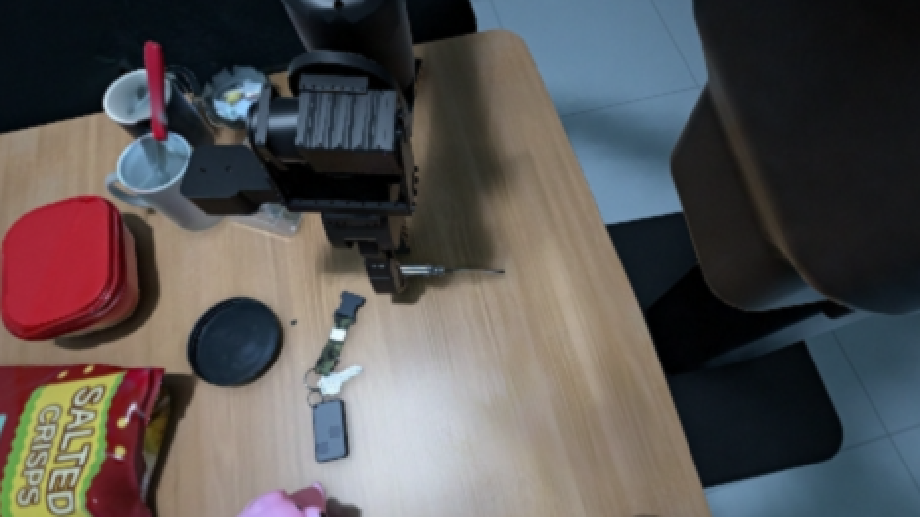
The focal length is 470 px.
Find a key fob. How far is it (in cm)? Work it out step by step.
Location: (331, 413)
Edges: (317, 461), (348, 293)
Apparent size = sqrt((348 - 317)^2 + (461 - 293)^2) = 171 px
Actual size: about 18.0 cm
Distance = focal length * actual size / apparent size = 470 * 18.0 / 171 = 49.5 cm
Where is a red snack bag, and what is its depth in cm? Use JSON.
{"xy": [72, 484], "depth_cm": 43.3}
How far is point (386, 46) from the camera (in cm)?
32.2
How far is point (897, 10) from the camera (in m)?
0.17
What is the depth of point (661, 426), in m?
0.51
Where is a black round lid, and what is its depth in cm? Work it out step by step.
Location: (250, 337)
Edges: (188, 342), (282, 342)
Apparent size = 282 - 188 = 94 px
Actual size: about 10.7 cm
Distance = focal length * actual size / apparent size = 470 * 10.7 / 94 = 53.5 cm
